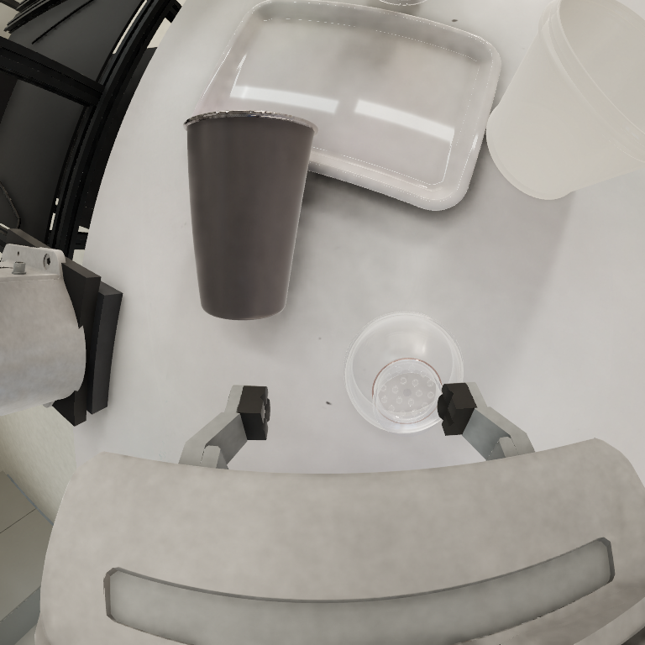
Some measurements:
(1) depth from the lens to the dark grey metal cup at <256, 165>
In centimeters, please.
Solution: 15.9cm.
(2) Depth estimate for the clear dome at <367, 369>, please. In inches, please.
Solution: 7.7in.
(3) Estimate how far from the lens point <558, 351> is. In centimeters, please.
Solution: 21.6cm.
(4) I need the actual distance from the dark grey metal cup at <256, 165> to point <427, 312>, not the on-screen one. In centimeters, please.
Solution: 15.7cm.
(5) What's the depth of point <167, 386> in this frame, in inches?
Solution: 11.4in.
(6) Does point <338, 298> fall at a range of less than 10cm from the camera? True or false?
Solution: False.
